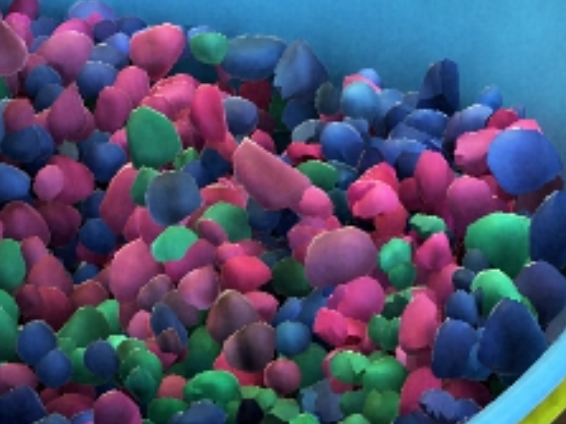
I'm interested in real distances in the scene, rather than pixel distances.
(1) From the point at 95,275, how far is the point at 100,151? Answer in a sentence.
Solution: As the crow flies, the point at 95,275 to the point at 100,151 is 0.016 meters.
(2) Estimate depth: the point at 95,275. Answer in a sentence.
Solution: The camera is separated from the point at 95,275 by 0.593 meters.
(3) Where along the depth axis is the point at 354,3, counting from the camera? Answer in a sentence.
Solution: The depth of the point at 354,3 is 0.607 meters.
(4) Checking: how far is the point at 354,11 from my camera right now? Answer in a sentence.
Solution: The camera is separated from the point at 354,11 by 0.607 meters.
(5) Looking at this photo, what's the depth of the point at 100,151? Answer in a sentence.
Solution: The point at 100,151 sits 0.600 meters from the camera.
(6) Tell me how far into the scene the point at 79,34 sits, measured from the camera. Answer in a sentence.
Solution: The depth of the point at 79,34 is 0.616 meters.
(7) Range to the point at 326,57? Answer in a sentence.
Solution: The camera is separated from the point at 326,57 by 0.611 meters.
